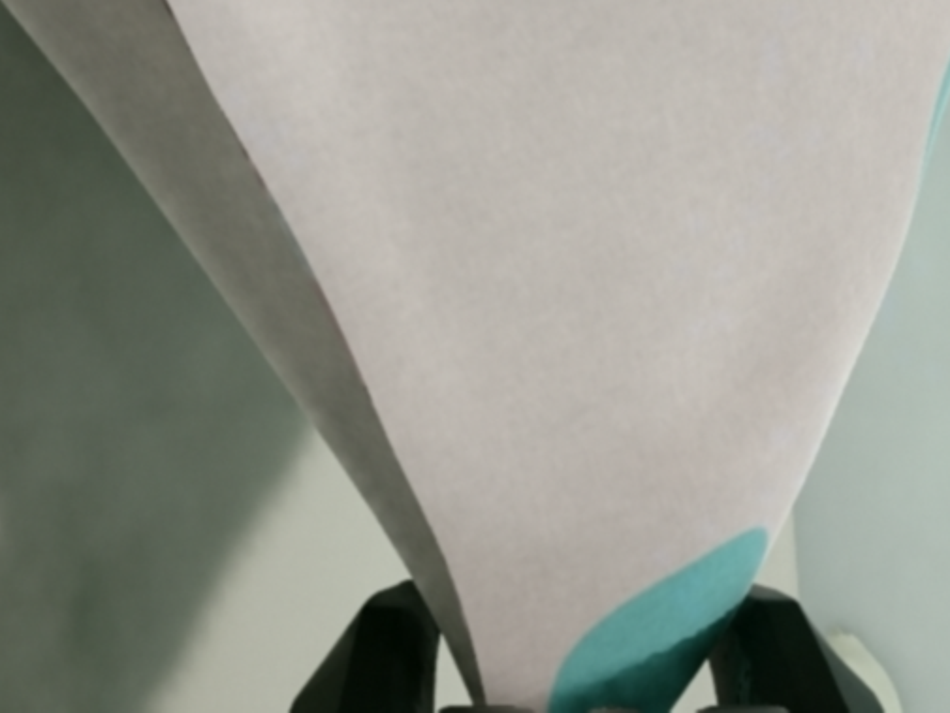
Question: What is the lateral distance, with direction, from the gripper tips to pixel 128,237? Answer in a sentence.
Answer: It comes to 3.5 inches left.

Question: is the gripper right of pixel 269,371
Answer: Yes.

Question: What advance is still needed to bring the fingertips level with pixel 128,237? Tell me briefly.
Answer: Around 2.4 inches to go.

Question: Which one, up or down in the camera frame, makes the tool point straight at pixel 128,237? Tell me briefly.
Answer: Up in the wrist-cam view.

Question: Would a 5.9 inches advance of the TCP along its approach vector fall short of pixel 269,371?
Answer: No.

